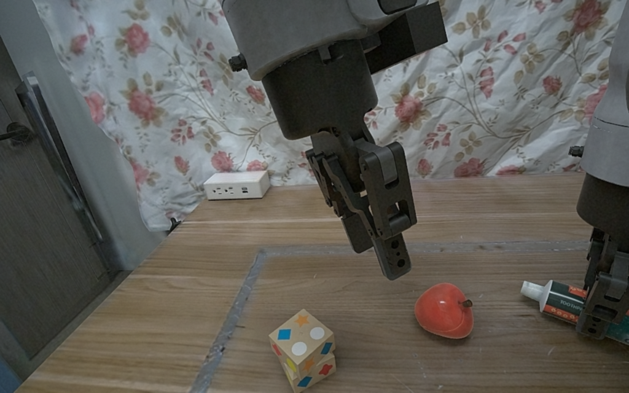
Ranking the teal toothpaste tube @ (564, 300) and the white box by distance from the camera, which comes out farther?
the white box
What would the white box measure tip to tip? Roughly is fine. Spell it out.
fifteen centimetres
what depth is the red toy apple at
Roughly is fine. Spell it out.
thirty-two centimetres
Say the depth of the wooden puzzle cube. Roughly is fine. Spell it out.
thirty centimetres
